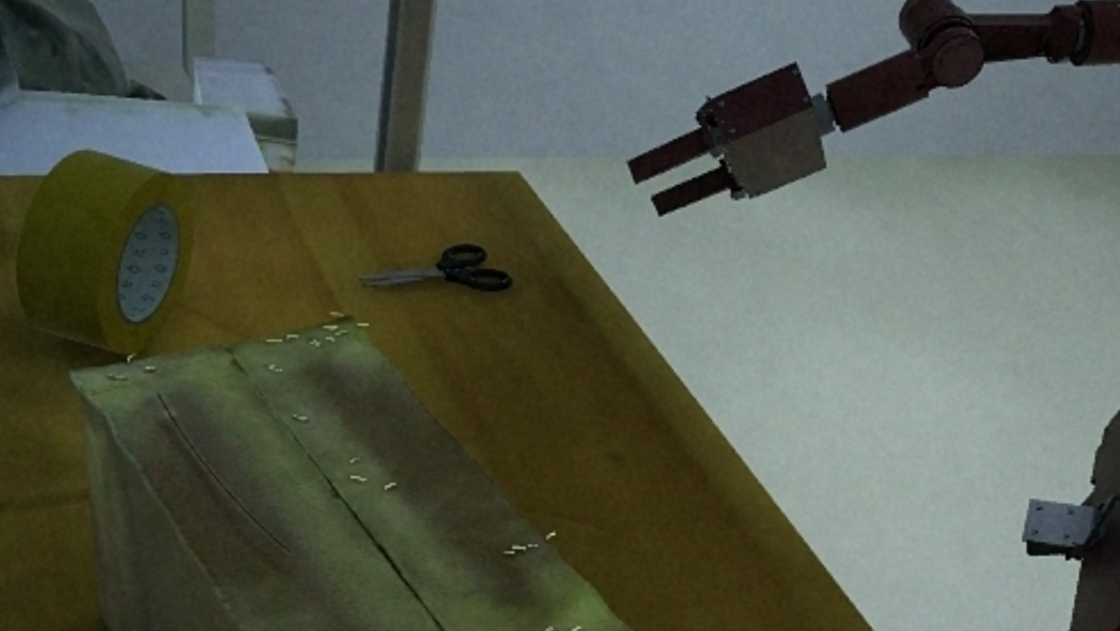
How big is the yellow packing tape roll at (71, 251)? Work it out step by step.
Actual size ≈ 11.8 cm
Edge pixels: (77, 341), (130, 161)
Size in the image = √((130 − 77)² + (341 − 161)²) = 188 px
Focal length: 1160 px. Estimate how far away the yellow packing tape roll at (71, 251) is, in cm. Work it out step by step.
Distance = focal length × actual size ÷ size in the image = 1160 × 11.8 ÷ 188 = 72.8 cm
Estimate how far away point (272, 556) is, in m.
0.47
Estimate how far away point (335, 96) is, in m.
2.49
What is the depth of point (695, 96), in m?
2.94
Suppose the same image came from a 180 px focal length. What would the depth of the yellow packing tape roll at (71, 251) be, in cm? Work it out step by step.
Distance = focal length × actual size ÷ size in the image = 180 × 11.8 ÷ 188 = 11.3 cm
